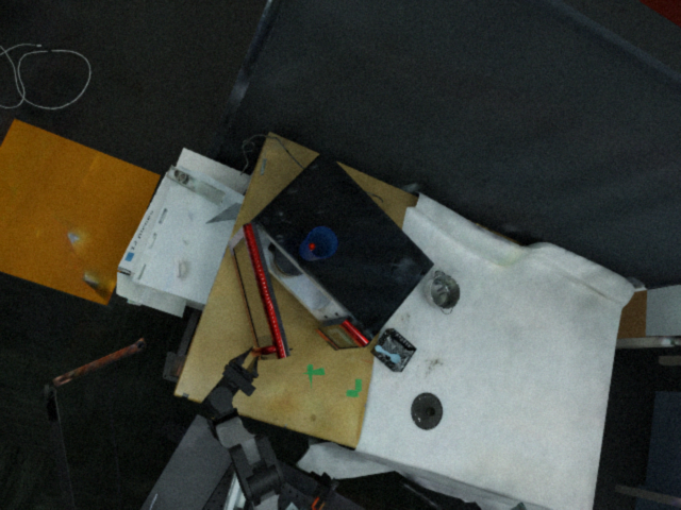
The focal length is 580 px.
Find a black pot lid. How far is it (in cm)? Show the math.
Position in the image: (424, 404)
Endpoints: (426, 392), (426, 430)
Apparent size = 430 - 392 = 38 px
Real size ~ 12.5 cm
Depth = focal length * real size / apparent size = 580 * 12.5 / 38 = 190.8 cm
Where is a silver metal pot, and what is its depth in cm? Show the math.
Position in the image: (446, 289)
Endpoints: (426, 282), (457, 301)
Apparent size = sqrt((457 - 426)**2 + (301 - 282)**2) = 36 px
Real size ~ 13.0 cm
Depth = focal length * real size / apparent size = 580 * 13.0 / 36 = 209.4 cm
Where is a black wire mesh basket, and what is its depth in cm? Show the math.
Position in the image: (391, 332)
Endpoints: (382, 363), (404, 338)
Apparent size = sqrt((404 - 382)**2 + (363 - 338)**2) = 33 px
Real size ~ 11.2 cm
Depth = focal length * real size / apparent size = 580 * 11.2 / 33 = 196.8 cm
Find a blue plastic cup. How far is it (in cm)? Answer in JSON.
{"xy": [325, 244], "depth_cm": 159.0}
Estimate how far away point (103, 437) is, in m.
2.25
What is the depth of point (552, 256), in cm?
220.7
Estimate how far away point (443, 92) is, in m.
1.55
